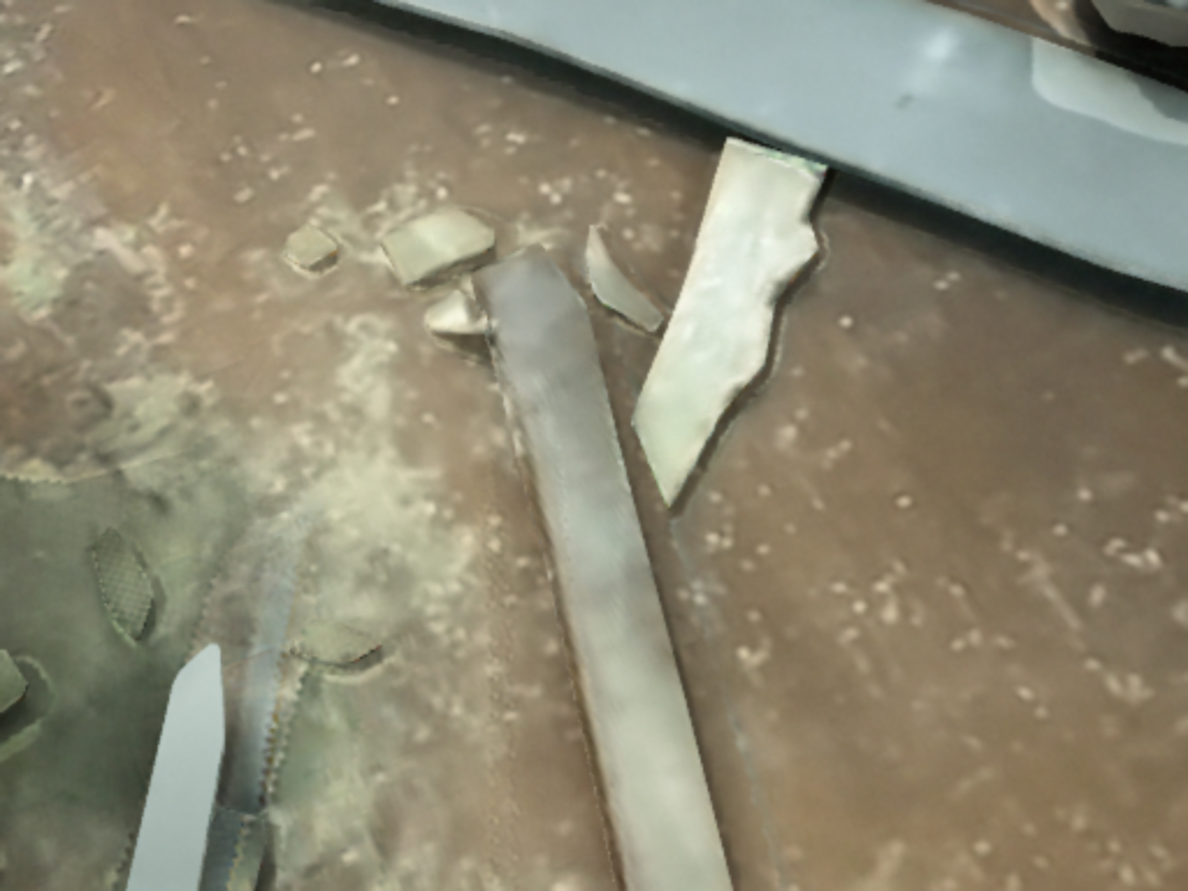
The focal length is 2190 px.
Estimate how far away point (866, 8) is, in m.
0.293
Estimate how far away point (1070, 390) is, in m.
0.266
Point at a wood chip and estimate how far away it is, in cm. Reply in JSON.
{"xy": [446, 228], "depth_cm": 28.1}
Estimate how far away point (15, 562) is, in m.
0.261
